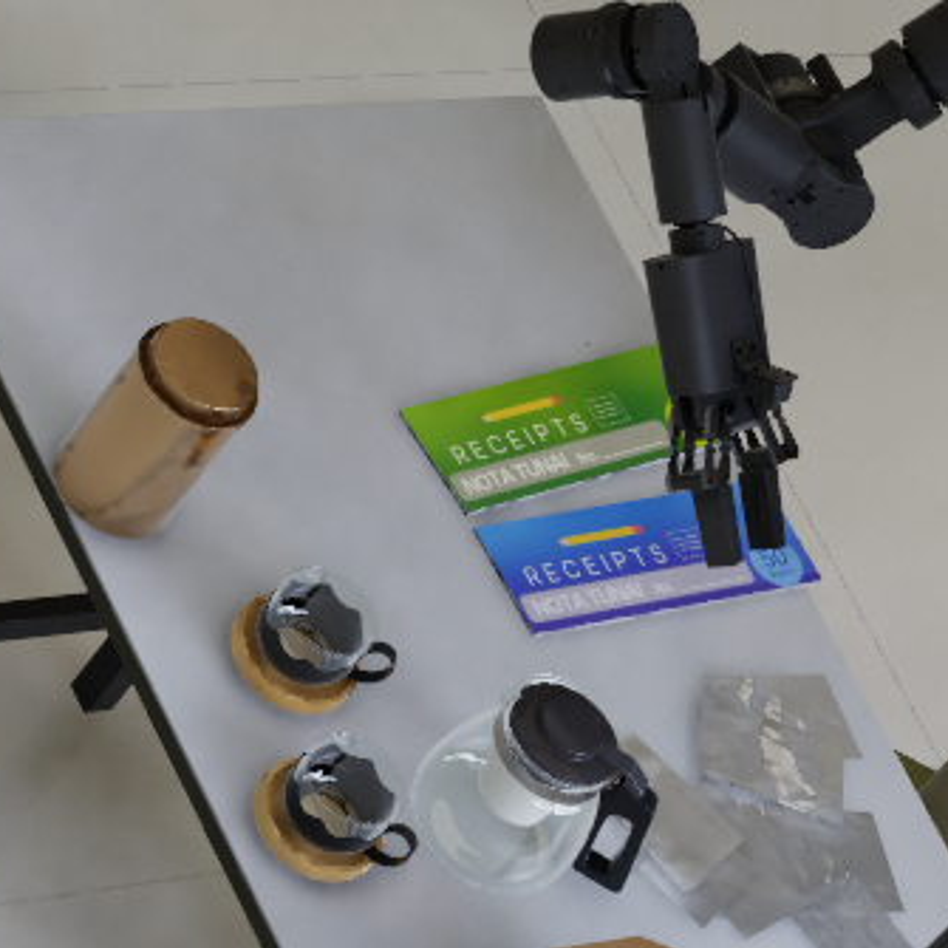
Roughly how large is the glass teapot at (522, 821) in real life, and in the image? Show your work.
Actual size ≈ 14.6 cm
Endpoints: (457, 877), (624, 736)
Apparent size = sqrt((624 - 457)^2 + (877 - 736)^2) = 219 px
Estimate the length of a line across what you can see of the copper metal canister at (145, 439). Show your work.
Actual size ≈ 8.6 cm
Endpoints: (96, 400), (197, 480)
Apparent size = sqrt((197 - 96)^2 + (480 - 400)^2) = 129 px
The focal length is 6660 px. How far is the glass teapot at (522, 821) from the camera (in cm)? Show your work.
Depth = focal length * actual size / apparent size = 6660 * 14.6 / 219 = 444.0 cm
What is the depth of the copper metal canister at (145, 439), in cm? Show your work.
Depth = focal length * actual size / apparent size = 6660 * 8.6 / 129 = 444.0 cm
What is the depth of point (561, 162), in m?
4.978
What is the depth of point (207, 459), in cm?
444.9
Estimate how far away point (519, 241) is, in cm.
489.7
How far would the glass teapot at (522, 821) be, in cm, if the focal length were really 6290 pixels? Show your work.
Depth = focal length * actual size / apparent size = 6290 * 14.6 / 219 = 419.3 cm
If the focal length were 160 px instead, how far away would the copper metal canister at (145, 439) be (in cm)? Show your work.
Depth = focal length * actual size / apparent size = 160 * 8.6 / 129 = 10.7 cm
